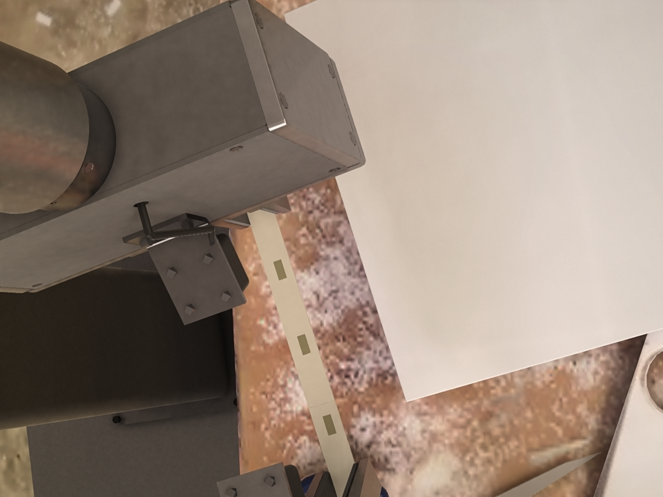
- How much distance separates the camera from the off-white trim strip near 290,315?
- about 49.8 cm
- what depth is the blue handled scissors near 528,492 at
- about 55.2 cm
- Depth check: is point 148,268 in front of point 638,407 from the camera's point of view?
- no
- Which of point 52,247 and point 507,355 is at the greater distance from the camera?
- point 507,355
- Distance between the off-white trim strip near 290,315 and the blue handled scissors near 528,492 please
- about 16.0 cm
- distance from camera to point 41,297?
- about 104.3 cm
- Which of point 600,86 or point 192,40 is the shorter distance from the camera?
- point 192,40
